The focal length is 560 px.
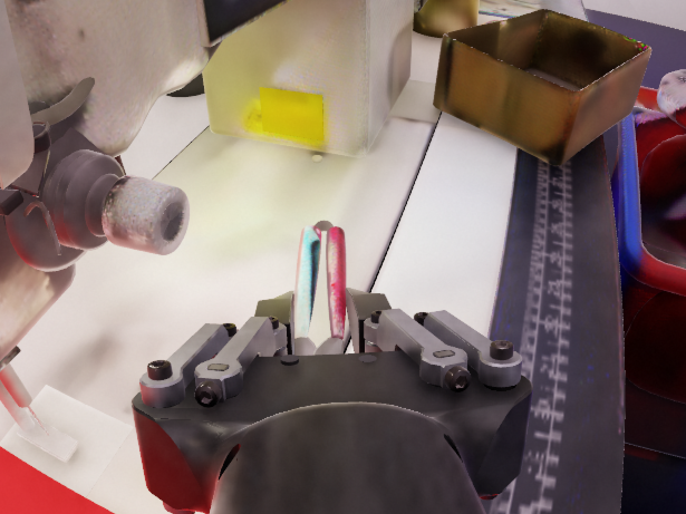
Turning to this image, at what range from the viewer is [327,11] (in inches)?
11.84

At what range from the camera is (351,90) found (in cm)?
33.0

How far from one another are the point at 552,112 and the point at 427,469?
1.023 ft

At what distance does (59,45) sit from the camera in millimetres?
109

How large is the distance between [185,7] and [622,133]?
676mm

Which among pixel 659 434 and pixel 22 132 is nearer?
pixel 22 132

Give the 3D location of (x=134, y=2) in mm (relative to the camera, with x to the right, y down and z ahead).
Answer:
(-54, -66, 127)

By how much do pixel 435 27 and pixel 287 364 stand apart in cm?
49.2

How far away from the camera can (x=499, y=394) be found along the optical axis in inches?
4.72

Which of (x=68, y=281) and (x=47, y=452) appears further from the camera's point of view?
(x=47, y=452)

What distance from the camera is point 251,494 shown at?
0.07 meters

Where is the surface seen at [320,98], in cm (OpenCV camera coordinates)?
(-1.4, -10.0, 34.1)

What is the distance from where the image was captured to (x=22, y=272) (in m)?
0.14

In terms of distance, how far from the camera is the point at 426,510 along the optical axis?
0.07 m

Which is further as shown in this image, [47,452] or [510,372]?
[47,452]

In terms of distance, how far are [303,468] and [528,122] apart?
13.07 inches

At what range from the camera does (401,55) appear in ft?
1.32

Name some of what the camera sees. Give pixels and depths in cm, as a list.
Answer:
- thread snips (313,239): 25.2 cm
- brown box (590,67): 43.4 cm
- silver-grey cylinder (163,221): 11.6 cm
